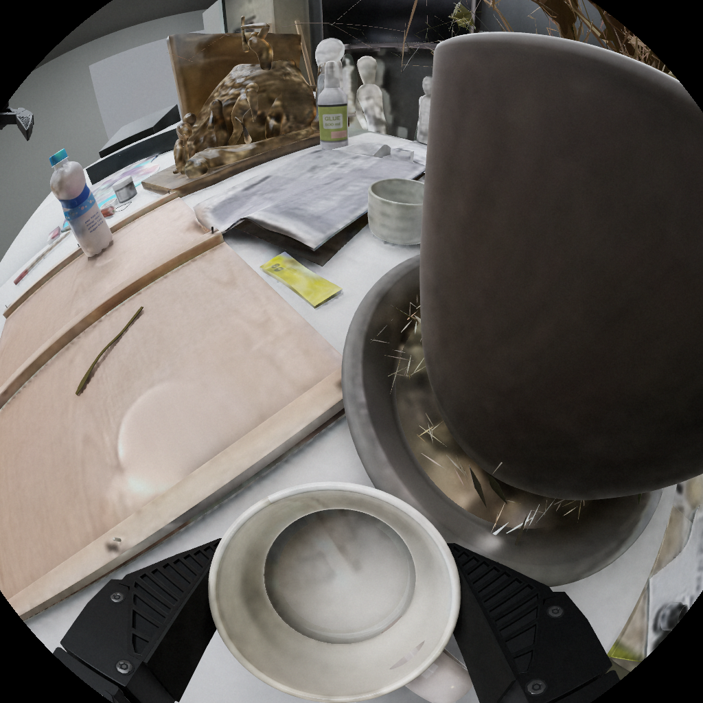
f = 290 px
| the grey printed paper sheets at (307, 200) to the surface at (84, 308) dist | 338 mm |
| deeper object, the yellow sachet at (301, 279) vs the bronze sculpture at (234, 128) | the bronze sculpture |
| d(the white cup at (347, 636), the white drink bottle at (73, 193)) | 606 mm |
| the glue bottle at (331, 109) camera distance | 495 mm |
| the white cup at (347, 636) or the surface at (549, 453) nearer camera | the surface at (549, 453) |
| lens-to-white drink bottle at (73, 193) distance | 260 mm |
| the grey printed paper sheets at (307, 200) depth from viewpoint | 343 mm |
